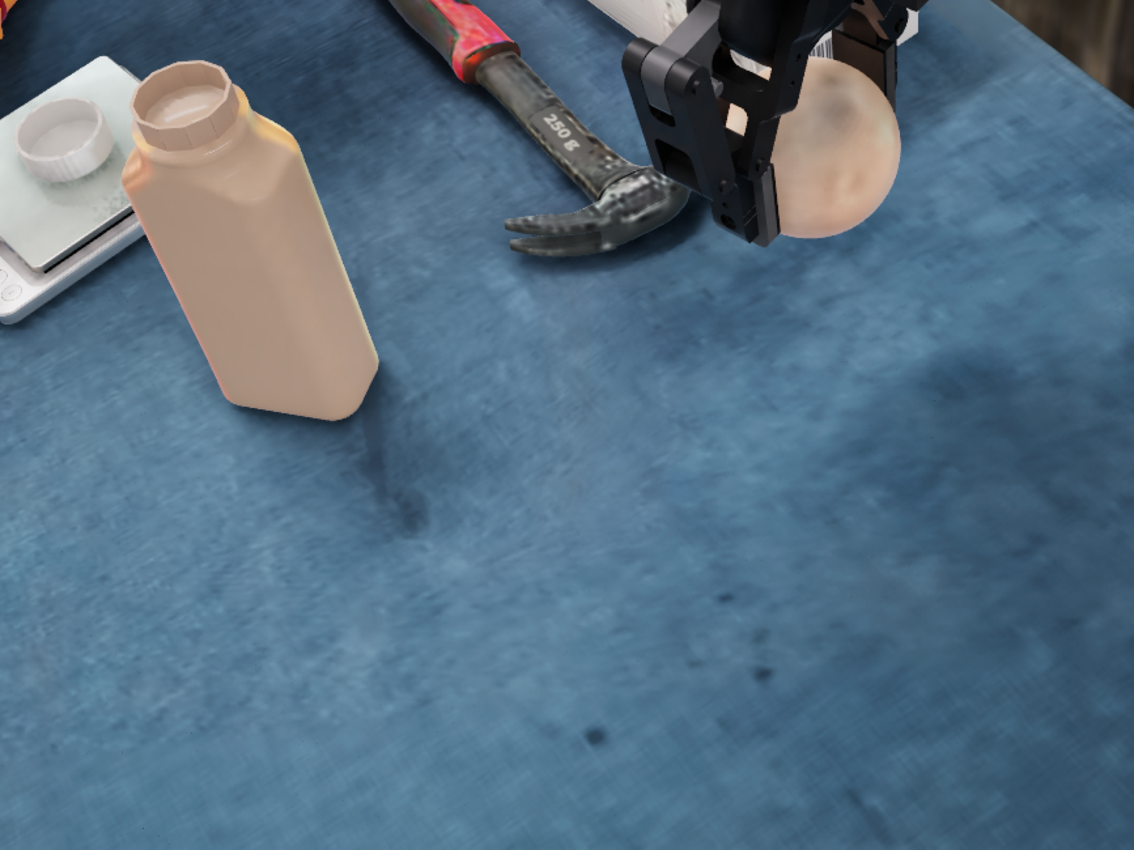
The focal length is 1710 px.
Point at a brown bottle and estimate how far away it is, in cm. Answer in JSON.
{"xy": [246, 247], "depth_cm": 61.2}
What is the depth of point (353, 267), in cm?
74.5
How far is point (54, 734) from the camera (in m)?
0.619
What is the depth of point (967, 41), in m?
0.788
